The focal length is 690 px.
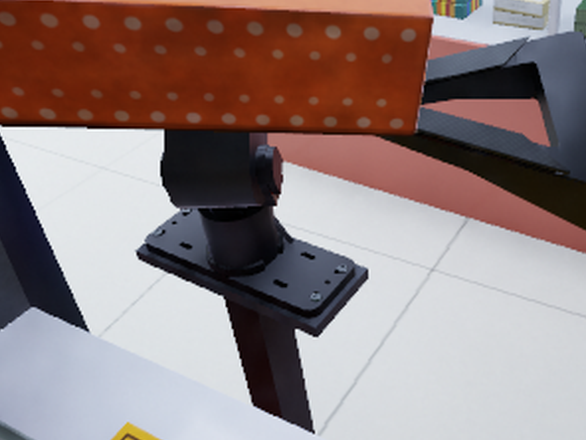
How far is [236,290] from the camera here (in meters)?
0.62

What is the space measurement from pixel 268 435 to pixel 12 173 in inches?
11.75

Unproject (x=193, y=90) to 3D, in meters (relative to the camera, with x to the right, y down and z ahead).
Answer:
(-0.018, -0.024, 0.130)

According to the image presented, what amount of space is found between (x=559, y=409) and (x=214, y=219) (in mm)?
1032

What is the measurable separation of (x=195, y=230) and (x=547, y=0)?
118.2cm

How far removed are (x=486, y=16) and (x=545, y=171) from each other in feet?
5.26

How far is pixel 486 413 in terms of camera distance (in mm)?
1368

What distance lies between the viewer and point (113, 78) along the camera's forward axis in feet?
0.42

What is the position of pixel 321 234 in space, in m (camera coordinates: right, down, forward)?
(0.082, 0.039, 1.885)

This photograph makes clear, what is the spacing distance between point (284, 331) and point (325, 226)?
1220 millimetres

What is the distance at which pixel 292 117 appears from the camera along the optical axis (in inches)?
5.28

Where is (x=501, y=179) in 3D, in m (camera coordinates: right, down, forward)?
(0.056, -0.011, 0.180)

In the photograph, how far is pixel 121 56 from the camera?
125 millimetres

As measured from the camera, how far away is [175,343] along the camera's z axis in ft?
5.42

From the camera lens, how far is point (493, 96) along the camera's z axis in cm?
20.4

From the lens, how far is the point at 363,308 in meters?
1.65

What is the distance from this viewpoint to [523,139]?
6.90 inches

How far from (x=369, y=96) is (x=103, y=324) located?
1.69 metres
